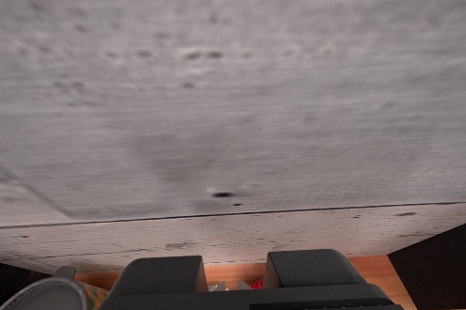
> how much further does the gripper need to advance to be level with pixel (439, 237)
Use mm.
about 13 millimetres
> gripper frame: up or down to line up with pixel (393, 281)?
down
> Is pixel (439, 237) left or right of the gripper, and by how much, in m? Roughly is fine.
right by 0.17 metres
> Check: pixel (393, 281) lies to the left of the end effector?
no
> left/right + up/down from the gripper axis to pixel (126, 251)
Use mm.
left by 79 millimetres; up by 28 millimetres
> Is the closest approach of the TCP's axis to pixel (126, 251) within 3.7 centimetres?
no
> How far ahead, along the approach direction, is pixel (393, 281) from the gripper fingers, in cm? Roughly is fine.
about 3 centimetres
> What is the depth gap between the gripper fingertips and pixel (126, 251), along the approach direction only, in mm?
about 6 millimetres
